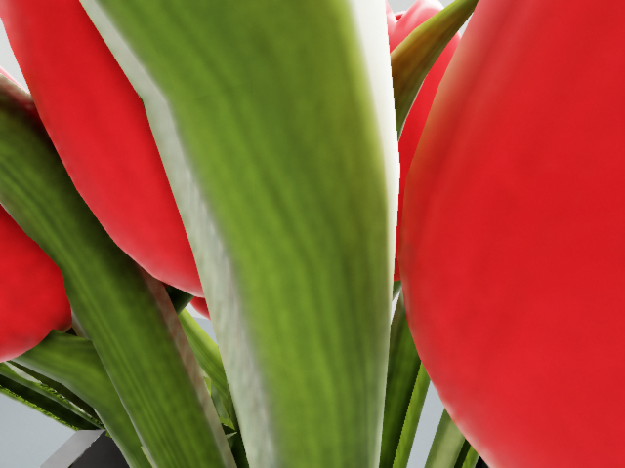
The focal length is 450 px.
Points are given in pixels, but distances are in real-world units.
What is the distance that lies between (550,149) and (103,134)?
1.20 inches

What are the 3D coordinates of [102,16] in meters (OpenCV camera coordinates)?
(-0.012, -0.012, 0.025)

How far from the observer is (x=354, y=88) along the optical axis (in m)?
0.027

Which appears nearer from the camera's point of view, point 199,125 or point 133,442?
point 199,125

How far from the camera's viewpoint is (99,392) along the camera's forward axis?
0.061 metres

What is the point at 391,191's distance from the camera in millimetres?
36

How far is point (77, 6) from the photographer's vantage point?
3.0 centimetres

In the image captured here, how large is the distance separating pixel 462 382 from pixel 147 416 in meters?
0.050

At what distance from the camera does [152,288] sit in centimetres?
5.9

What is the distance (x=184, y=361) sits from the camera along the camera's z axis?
6.3 centimetres

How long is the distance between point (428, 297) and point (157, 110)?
0.82 inches

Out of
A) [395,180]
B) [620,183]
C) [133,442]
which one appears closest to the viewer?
[620,183]

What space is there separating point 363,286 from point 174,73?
0.020 m

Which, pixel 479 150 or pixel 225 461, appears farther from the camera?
pixel 225 461

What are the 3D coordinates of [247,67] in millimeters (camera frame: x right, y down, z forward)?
(-3, -8, 23)

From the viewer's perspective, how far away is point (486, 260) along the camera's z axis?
0.021 metres

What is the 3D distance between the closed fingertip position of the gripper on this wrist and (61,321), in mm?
56

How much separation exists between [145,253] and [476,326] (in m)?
0.031

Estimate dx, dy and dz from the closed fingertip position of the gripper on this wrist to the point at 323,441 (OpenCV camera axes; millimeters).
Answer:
(1, -26, -46)

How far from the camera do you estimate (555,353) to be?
0.018 metres

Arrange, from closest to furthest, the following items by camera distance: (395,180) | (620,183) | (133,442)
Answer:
(620,183) → (395,180) → (133,442)

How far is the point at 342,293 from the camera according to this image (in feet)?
0.107

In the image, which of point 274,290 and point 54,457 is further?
point 54,457

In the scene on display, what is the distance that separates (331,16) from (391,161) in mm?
13

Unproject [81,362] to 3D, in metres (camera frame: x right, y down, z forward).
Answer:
(-0.030, 0.016, 0.058)
